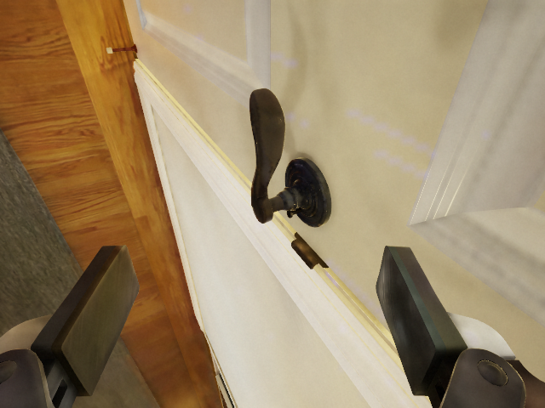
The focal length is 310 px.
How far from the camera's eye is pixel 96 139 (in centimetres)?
101.6

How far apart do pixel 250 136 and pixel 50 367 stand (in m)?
0.315

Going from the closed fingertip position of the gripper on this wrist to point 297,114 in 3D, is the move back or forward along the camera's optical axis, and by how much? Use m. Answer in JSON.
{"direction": "forward", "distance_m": 0.142}

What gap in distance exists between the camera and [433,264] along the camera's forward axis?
7.20 inches

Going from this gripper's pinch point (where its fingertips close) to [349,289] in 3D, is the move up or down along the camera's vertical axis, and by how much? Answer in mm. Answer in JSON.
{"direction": "down", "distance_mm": 62}

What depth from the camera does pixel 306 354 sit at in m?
0.412

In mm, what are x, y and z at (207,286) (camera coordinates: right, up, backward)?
(-225, -287, -1068)

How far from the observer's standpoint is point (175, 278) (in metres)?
1.541

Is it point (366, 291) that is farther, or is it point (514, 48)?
point (366, 291)

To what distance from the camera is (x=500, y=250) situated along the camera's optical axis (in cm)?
15.5

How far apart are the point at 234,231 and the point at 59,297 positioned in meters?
1.126

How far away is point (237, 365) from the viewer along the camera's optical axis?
102.3cm

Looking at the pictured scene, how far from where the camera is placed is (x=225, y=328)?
0.999 metres

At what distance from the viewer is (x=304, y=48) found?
0.226 m

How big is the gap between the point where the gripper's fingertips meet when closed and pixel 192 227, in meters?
0.858

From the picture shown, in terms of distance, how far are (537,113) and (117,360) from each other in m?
1.986

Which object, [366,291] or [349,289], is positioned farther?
[349,289]

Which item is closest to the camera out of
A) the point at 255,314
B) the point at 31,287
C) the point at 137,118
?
the point at 255,314

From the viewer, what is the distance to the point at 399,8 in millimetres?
152

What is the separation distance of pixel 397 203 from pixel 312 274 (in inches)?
5.52

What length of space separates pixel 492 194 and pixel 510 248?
29 millimetres

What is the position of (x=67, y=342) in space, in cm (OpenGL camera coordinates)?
(-4.8, -3.3, -7.2)

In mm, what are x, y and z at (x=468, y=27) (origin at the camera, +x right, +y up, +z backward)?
(82, 73, -129)

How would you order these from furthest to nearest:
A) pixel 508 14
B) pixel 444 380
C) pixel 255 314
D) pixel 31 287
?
pixel 31 287 > pixel 255 314 > pixel 508 14 > pixel 444 380

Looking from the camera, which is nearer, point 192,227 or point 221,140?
point 221,140

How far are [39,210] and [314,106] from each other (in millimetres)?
1148

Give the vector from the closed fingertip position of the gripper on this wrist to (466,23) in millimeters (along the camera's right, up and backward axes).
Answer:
(86, 91, -11)
